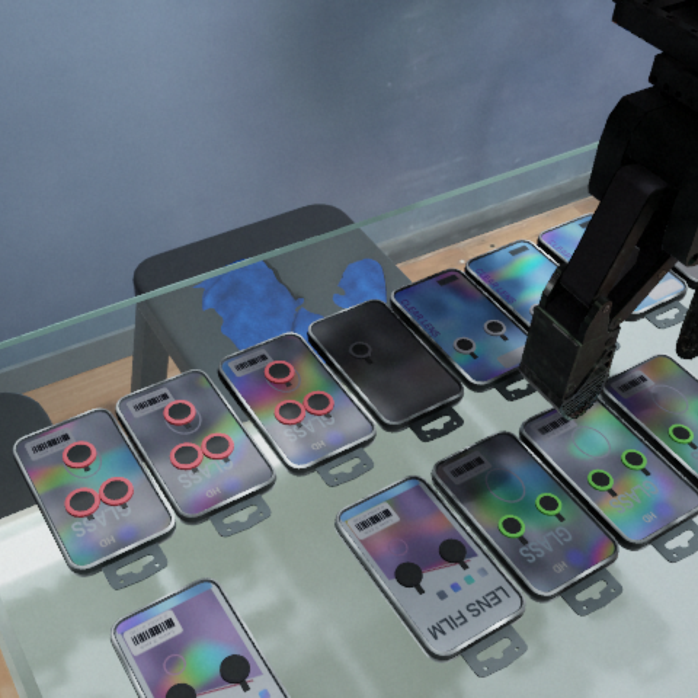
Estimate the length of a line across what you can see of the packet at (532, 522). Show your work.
True size ≈ 10.6 cm
Edges: (467, 446), (604, 606)
Size in pixels = sqrt((604 - 467)^2 + (606 - 446)^2) = 211 px
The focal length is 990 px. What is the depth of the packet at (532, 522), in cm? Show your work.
Depth = focal length * true size / size in pixels = 990 * 10.6 / 211 = 49.7 cm
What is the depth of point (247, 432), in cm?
52.5
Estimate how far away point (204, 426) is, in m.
0.528
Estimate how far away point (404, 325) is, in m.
0.589
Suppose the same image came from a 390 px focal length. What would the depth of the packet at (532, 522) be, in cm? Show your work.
Depth = focal length * true size / size in pixels = 390 * 10.6 / 211 = 19.6 cm
